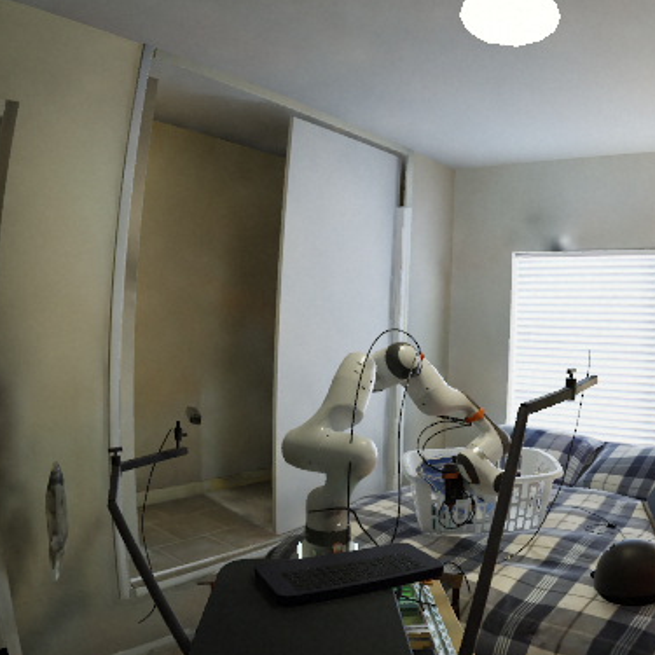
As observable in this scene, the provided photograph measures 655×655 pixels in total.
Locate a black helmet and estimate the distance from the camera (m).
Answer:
(619, 572), 1.408 m

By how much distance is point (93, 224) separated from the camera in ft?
6.80

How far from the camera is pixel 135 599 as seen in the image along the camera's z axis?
2219 millimetres

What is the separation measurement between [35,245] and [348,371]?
1171 millimetres

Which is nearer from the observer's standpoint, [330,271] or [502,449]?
[502,449]

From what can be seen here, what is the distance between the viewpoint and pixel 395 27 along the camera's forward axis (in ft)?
6.26

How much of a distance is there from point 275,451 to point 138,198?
130.9 cm

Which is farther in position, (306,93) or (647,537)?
(306,93)

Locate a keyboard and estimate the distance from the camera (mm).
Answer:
(392,563), 1201 mm

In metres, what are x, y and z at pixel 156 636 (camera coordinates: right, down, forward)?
(-0.757, 1.290, 2.281)

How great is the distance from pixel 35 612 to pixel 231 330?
80.90 inches

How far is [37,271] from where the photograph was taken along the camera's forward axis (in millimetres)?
1925

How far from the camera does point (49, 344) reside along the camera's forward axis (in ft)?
6.47

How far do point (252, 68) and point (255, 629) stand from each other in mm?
2133

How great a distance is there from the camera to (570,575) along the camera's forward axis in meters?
1.63

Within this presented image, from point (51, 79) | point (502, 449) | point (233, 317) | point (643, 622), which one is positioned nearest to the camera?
point (643, 622)

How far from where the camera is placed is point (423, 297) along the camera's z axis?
3640 mm

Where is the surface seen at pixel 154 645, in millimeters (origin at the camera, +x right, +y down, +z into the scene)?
(-760, 1315, 2248)

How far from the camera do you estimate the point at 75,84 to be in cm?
195.4
